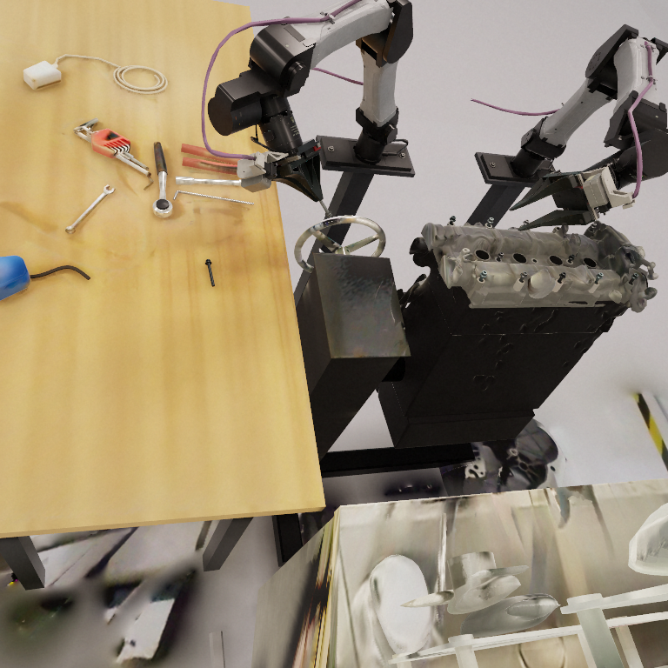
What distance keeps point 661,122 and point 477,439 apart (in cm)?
79.5

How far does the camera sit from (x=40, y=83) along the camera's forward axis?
124.5 centimetres

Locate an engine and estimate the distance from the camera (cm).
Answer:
(468, 344), 119.6 cm

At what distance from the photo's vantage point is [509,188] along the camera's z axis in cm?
158.5

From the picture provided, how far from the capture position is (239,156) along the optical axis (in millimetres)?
891

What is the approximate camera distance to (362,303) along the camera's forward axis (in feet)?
3.684

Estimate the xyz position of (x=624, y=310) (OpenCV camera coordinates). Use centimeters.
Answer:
(56.7, -4.7, 120.8)

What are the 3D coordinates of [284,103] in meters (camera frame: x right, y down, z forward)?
(-0.076, -0.356, 0.958)

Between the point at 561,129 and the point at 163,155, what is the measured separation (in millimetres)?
857

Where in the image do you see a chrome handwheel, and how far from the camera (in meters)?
(326, 240), 1.207 meters

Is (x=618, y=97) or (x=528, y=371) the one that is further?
(x=528, y=371)

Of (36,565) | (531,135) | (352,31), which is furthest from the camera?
(531,135)

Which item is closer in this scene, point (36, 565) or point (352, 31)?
point (352, 31)

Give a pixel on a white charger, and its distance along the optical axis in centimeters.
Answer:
(40,71), 124.4 centimeters

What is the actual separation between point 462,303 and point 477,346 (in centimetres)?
13.8

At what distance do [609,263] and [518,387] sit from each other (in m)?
0.329

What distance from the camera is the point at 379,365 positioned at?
1.134 m

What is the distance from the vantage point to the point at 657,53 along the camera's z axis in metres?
1.113

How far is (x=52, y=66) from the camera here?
126.3 cm

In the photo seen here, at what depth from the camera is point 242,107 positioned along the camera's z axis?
906 mm
